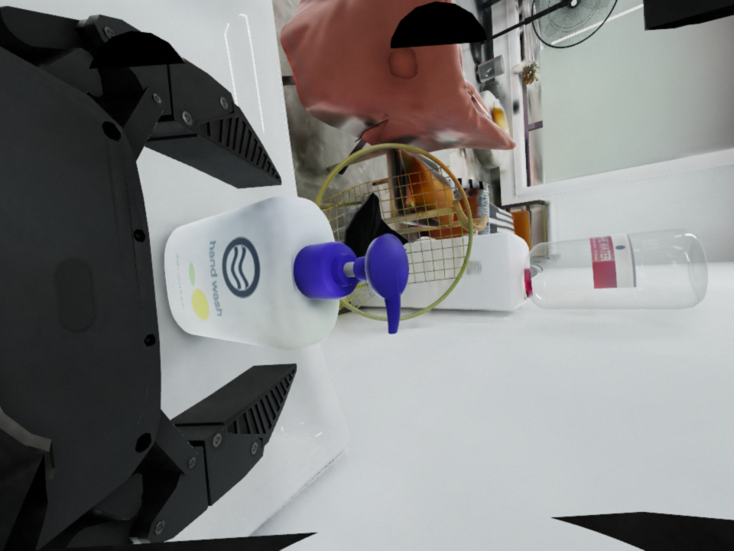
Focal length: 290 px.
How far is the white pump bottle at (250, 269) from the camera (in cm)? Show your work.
Real size ≈ 8.3 cm
Edges: (245, 205), (256, 345)
Apparent size = √((256 − 245)² + (345 − 205)²) = 140 px
Depth = focal length × real size ÷ apparent size = 290 × 8.3 ÷ 140 = 17.2 cm
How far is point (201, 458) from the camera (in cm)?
9.8
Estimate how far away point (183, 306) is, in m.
0.213
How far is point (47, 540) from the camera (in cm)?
4.7
